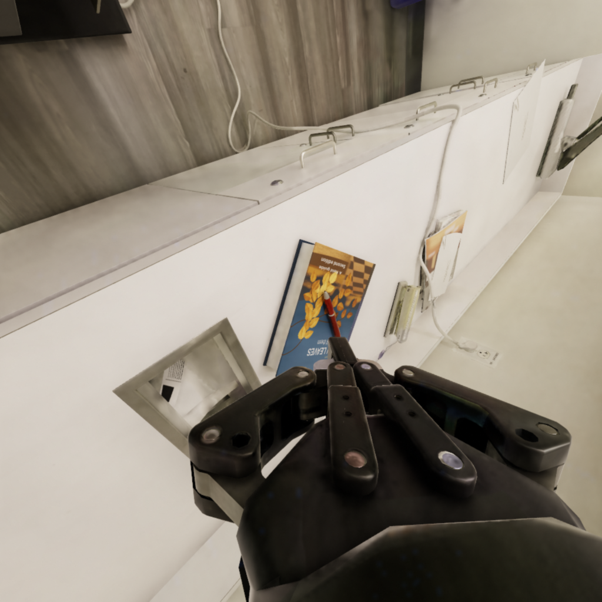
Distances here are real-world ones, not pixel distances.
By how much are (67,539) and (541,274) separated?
4.825ft

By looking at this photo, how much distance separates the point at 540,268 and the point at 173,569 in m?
1.477

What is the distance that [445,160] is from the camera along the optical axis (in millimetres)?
641

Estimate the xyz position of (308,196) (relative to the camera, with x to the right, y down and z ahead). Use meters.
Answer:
(0.013, -0.168, 0.412)

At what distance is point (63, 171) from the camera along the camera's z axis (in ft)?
2.708

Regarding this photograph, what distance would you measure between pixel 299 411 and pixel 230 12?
144.1cm

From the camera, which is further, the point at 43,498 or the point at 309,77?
the point at 309,77

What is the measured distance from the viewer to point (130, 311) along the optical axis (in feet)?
0.983

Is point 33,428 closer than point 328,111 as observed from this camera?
Yes

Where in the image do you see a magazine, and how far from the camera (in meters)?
[437, 238], 0.736 meters

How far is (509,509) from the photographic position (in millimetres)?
62

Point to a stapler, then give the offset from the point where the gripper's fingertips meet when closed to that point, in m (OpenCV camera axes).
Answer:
(552, 161), offset (1.213, -0.715, 1.091)

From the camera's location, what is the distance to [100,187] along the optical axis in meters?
0.896

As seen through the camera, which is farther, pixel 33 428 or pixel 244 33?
pixel 244 33

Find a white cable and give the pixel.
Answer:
[322, 129]

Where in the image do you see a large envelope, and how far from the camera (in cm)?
(519, 143), 97.8 cm

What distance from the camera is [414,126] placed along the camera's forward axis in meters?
0.663

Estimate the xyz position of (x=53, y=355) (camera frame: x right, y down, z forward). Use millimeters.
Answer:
(-256, 56, 266)

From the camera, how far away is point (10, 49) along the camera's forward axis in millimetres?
684

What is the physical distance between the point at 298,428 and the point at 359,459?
0.053 m

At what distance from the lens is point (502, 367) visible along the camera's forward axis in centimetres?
74.3
